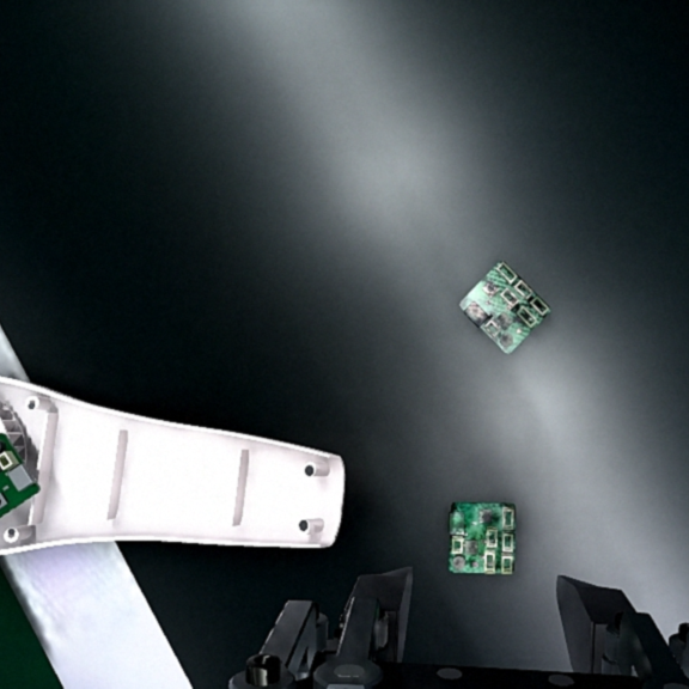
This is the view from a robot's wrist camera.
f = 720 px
does the gripper need to shift left to line up with the surface at x=108, y=74
(Y/N)
Answer: Y.
Which side of the fingers is the surface at x=394, y=93 on, and how far over? Measure in mm. Say it as you would aloud.
Answer: Left thirty-one millimetres.
Please report the distance between the fingertips and the surface at x=513, y=226. Measure in mm. Say it as you would aloud.
Answer: One hundred twenty-one millimetres.
How far away does the surface at x=108, y=74 sit from the point where this was shot? Measure in mm. Say it as you would aloud.
Answer: Two hundred sixty-four millimetres.
